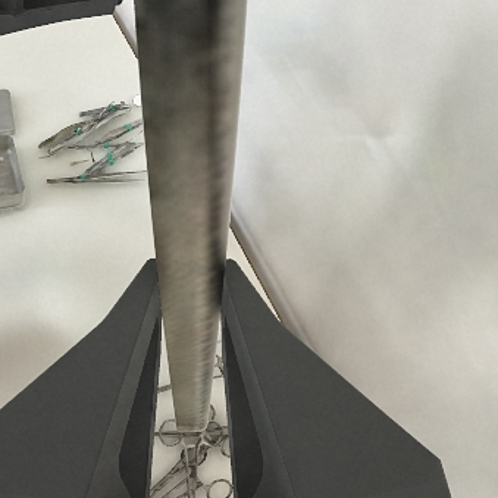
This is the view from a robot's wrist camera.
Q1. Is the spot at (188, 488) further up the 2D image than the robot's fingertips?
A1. No.

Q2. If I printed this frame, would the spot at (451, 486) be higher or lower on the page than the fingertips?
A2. Lower.

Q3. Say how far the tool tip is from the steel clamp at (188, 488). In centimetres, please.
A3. 34.9 centimetres.

